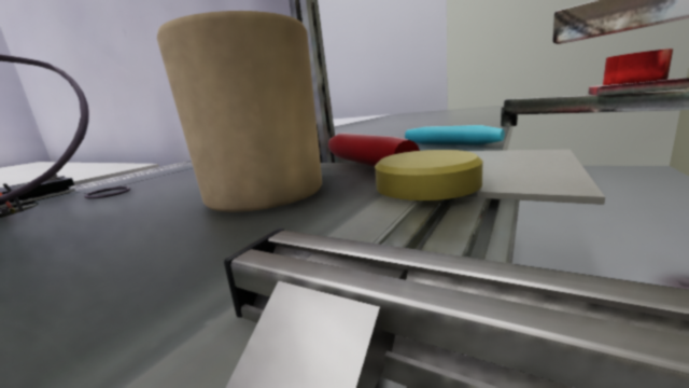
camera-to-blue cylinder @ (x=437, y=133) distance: 46.3 cm
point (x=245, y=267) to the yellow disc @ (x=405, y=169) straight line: 14.5 cm
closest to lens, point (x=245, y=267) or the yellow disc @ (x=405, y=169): point (x=245, y=267)
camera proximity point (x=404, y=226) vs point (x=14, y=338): point (x=14, y=338)
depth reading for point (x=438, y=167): 21.2 cm
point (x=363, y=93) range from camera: 176.1 cm
